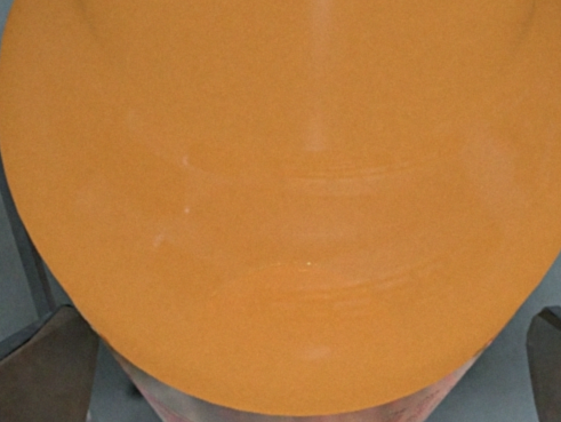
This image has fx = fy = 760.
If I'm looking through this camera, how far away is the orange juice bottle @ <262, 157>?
It's roughly 2.3 inches from the lens.
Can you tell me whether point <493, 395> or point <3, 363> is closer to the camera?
Point <3, 363>, it seems.
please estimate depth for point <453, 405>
The camera is 7.5 inches from point <453, 405>.
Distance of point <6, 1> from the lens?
9.8 inches, roughly.
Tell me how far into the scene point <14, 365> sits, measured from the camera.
4.4 inches from the camera.
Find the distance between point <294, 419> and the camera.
Roughly 3.3 inches from the viewpoint.
